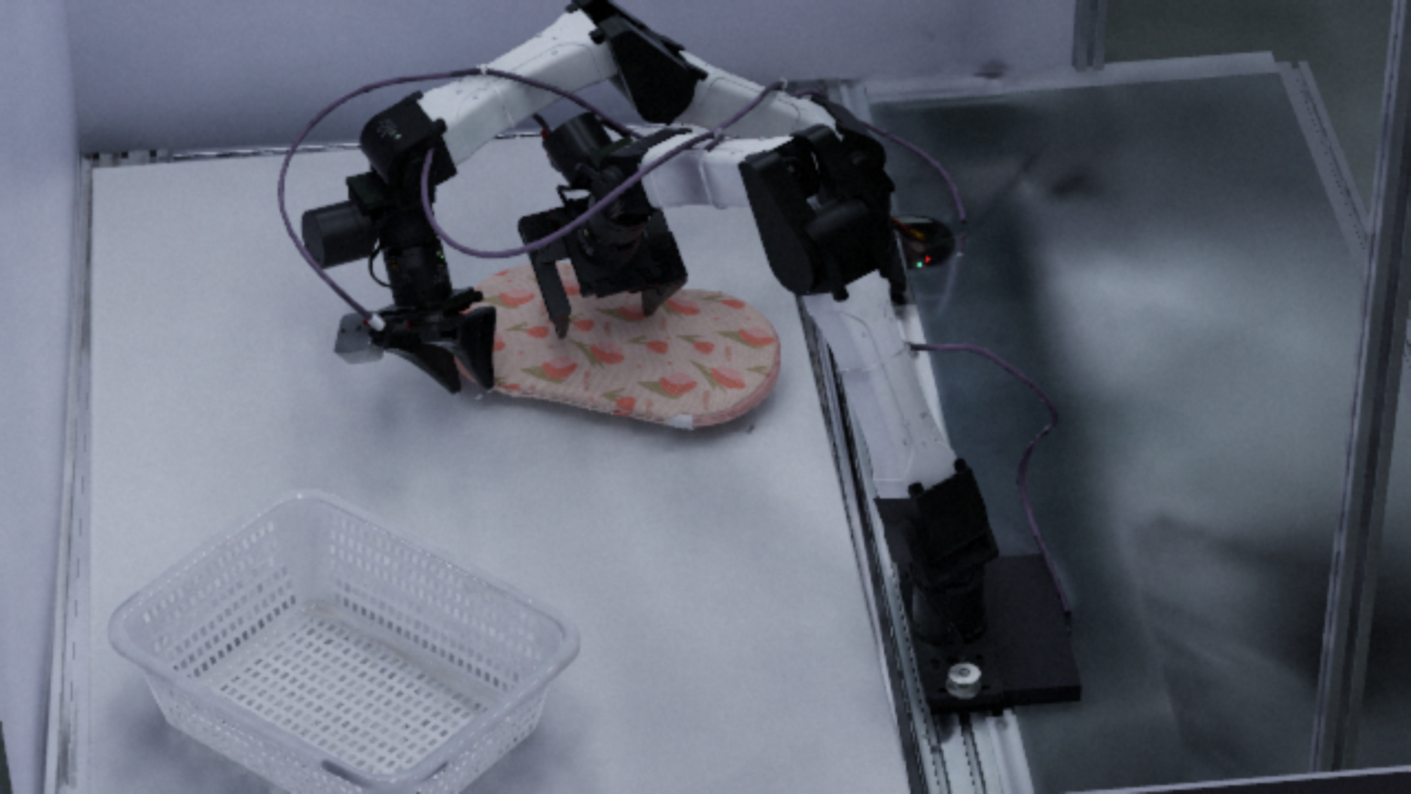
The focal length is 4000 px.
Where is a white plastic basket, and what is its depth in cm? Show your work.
Pixel: (199, 693)
Endpoints: (173, 564), (511, 748)
Apparent size = sqrt((511 - 173)^2 + (748 - 564)^2) = 385 px
Real size ≈ 33.7 cm
Distance = focal length * real size / apparent size = 4000 * 33.7 / 385 = 350.1 cm
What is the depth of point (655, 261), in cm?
380.0
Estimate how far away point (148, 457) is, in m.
3.796
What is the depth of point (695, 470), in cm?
377.4
